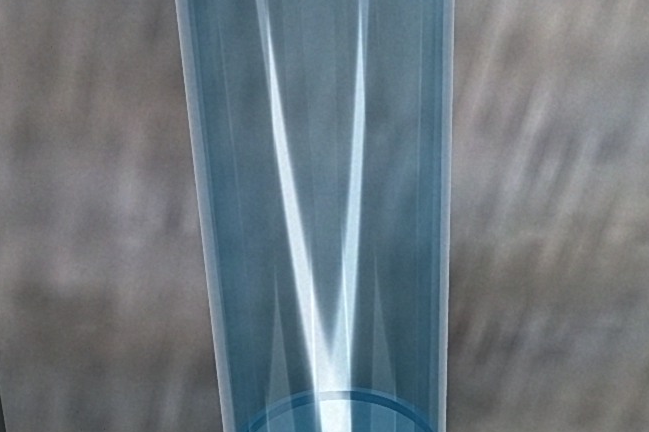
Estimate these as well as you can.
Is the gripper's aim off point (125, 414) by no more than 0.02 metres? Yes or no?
No.
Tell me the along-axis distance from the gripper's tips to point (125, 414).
~0.018 metres.
